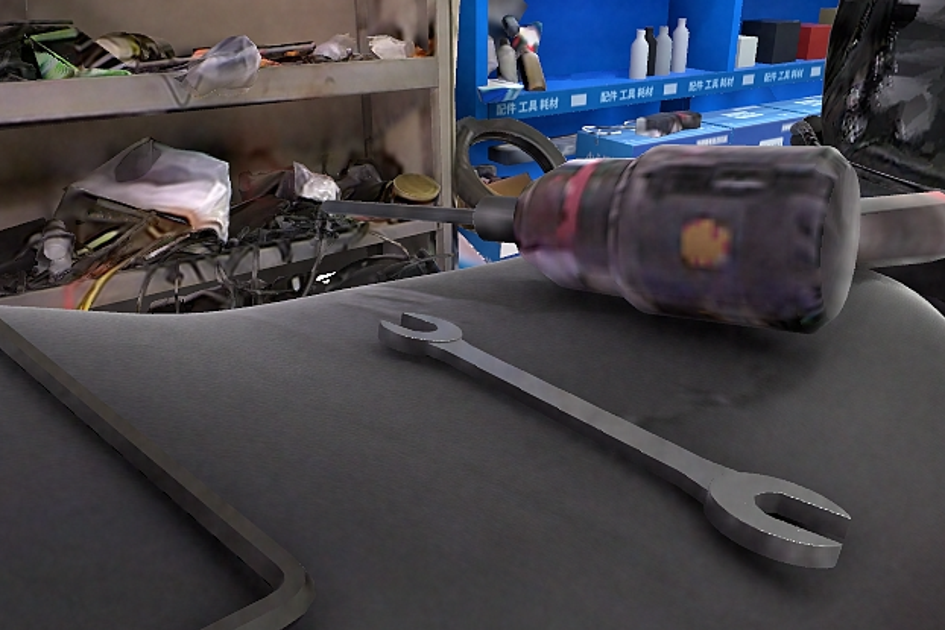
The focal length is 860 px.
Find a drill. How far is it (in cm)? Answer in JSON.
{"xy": [745, 214], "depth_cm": 27.8}
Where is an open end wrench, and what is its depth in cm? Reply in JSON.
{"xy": [746, 515], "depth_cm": 19.4}
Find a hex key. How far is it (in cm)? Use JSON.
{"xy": [287, 580], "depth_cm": 11.7}
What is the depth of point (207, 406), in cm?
18.9
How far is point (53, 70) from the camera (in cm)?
167.6
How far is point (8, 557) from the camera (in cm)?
12.0
